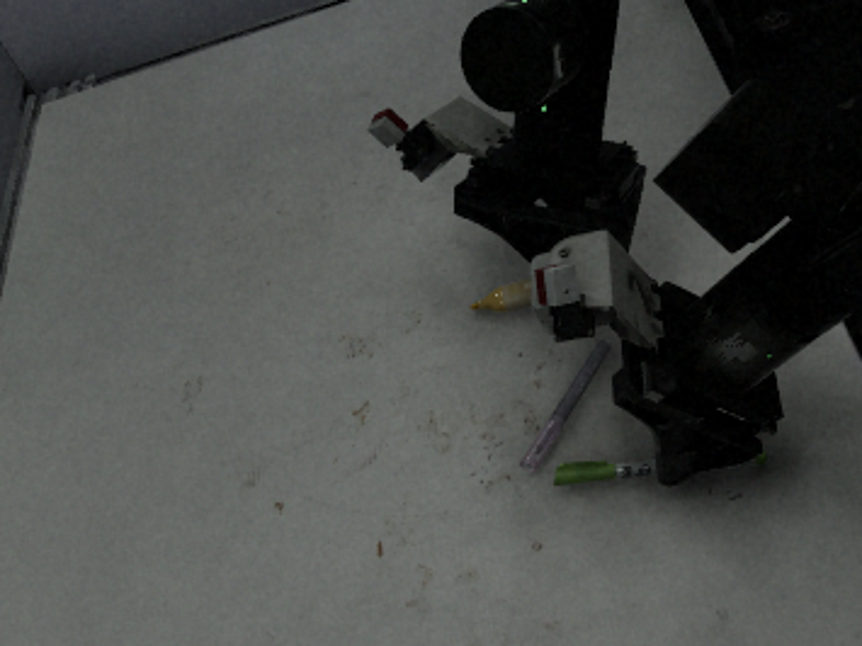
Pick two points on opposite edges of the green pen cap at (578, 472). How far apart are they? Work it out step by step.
Physical size ≈ 3.9 cm
Edges: (556, 475), (613, 468)
Size in the image = √((613 - 556)² + (475 - 468)²) = 57 px
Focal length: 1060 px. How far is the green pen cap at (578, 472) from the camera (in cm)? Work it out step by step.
Depth = focal length × physical size / size in the image = 1060 × 3.9 / 57 = 72.5 cm
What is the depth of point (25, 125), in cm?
124.6
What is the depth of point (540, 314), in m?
0.57
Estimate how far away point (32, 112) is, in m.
1.27
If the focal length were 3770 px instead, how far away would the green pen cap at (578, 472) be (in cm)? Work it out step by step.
Depth = focal length × physical size / size in the image = 3770 × 3.9 / 57 = 257.9 cm
